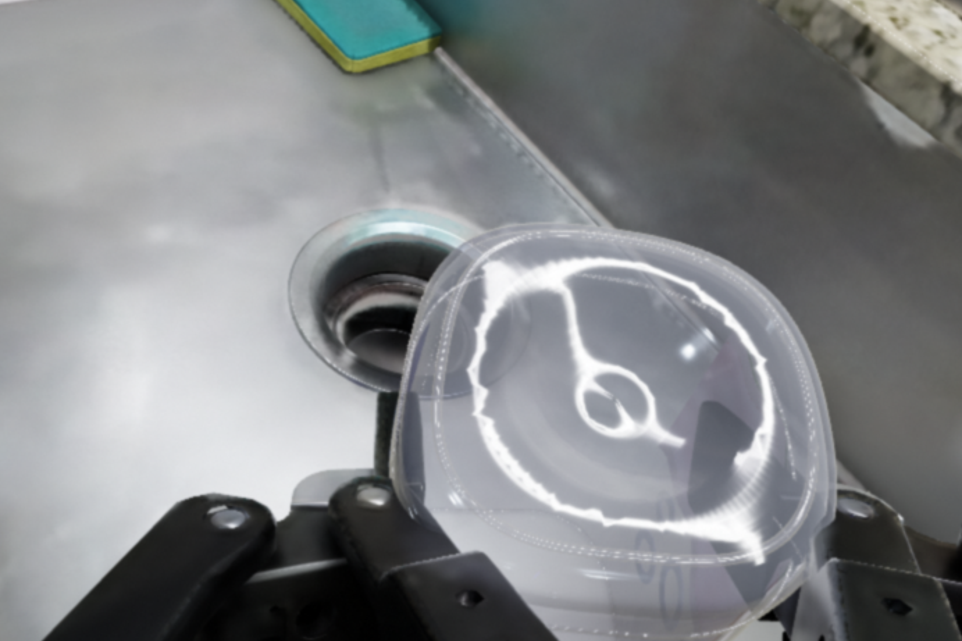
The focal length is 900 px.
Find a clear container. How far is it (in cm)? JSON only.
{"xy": [602, 459], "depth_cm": 12.0}
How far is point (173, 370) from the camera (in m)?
0.366
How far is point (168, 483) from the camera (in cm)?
33.4
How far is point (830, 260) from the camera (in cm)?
36.7
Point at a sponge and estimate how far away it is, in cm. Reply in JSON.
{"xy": [337, 2], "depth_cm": 52.9}
